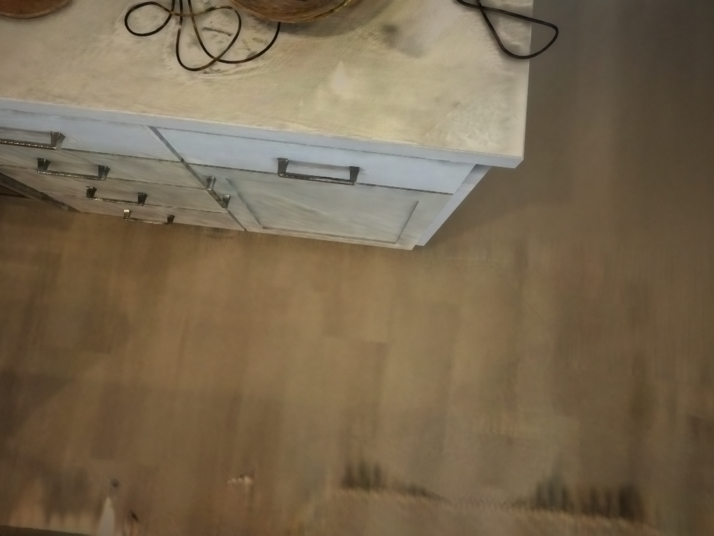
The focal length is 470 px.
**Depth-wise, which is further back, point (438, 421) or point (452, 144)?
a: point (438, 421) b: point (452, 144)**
a

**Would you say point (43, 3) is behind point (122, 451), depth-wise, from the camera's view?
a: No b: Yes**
a

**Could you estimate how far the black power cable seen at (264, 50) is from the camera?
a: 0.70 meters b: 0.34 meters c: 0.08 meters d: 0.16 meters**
a

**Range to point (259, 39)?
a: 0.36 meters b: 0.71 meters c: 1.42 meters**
b

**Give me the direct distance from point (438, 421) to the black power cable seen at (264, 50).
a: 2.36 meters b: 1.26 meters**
b

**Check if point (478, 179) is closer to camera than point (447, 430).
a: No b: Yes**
b

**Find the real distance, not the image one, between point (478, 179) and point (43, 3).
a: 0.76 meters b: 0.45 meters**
a

